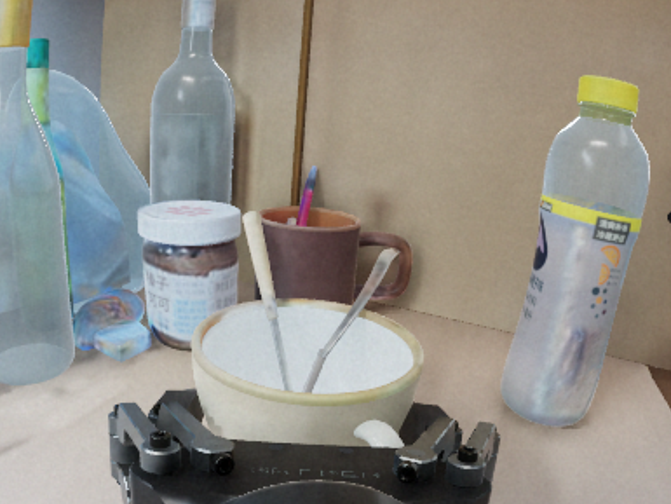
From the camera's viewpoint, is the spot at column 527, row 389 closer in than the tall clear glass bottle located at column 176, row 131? Yep.
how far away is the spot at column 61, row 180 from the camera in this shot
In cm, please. 37.2
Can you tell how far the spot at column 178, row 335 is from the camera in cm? 36.9
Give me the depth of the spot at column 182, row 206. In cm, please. 39.7
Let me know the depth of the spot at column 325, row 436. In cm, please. 15.9
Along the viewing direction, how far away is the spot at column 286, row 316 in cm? 24.0
